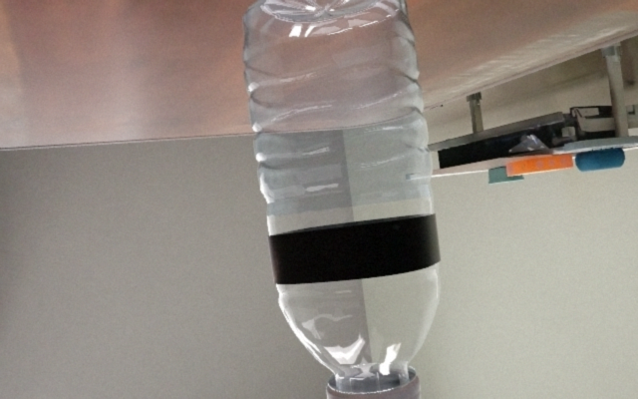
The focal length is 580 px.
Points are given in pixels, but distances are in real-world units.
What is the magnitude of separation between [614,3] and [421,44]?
8.7cm

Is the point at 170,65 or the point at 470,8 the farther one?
the point at 170,65

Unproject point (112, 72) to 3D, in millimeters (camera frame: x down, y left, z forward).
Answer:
(-59, 96, 271)

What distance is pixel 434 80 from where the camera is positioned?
38.5cm

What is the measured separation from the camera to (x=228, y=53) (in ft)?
0.866

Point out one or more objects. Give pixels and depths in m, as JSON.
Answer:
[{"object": "water bottle", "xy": [345, 284], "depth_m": 0.181}]

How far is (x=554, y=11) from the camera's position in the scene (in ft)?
0.863

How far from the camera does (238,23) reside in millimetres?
226

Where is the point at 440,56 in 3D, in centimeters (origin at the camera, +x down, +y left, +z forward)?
(-7.9, -6.7, 32.1)

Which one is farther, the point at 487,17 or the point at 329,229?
the point at 487,17

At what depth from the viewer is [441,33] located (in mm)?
275

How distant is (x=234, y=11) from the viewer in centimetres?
21.2

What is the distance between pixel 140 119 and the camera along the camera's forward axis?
39.1cm

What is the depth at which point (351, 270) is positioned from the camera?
0.590 feet

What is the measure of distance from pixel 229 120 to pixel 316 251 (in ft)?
0.899

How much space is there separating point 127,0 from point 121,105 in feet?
0.529

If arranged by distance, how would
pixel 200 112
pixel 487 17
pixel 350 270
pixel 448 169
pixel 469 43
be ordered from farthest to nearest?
pixel 448 169
pixel 200 112
pixel 469 43
pixel 487 17
pixel 350 270

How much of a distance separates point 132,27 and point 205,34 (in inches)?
1.19
